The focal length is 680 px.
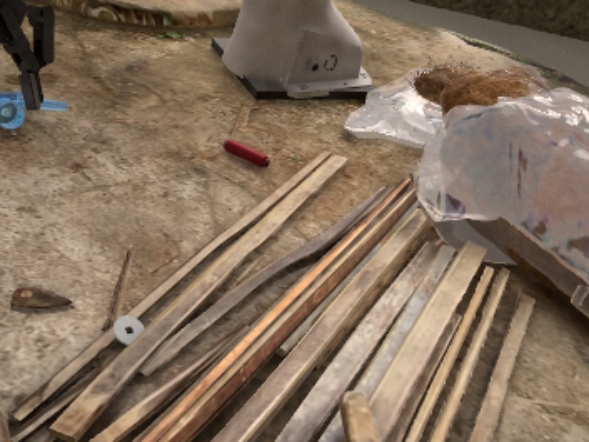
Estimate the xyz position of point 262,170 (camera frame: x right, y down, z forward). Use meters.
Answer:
(-0.035, -0.057, 0.767)

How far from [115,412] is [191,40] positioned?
27.09 inches

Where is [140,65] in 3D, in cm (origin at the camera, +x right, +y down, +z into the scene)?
(-20.5, -20.8, 91.5)

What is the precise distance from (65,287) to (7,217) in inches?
4.08

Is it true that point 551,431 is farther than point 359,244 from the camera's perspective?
No

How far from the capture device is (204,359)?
51.1 centimetres

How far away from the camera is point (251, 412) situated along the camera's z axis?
0.47 m

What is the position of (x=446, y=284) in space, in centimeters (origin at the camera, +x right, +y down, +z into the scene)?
(14.5, 6.0, 63.8)

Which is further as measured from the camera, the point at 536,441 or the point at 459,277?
the point at 459,277

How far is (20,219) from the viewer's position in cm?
60.7

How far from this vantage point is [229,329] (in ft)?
1.81

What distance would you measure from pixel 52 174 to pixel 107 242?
0.12 meters

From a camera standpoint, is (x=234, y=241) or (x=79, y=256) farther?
(x=234, y=241)

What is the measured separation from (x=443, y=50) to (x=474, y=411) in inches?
30.91

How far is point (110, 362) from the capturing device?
1.604 feet

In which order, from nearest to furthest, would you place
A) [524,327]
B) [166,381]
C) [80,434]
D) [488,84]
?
[80,434] < [166,381] < [524,327] < [488,84]

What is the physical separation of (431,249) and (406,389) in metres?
0.22

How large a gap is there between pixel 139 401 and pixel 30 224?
215mm

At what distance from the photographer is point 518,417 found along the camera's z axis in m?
0.54

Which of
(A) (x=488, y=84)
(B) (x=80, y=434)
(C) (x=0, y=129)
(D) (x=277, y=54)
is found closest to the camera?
(B) (x=80, y=434)

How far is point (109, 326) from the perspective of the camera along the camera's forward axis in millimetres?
528

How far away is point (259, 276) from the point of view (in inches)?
23.87

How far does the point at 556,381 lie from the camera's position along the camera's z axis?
0.59 meters
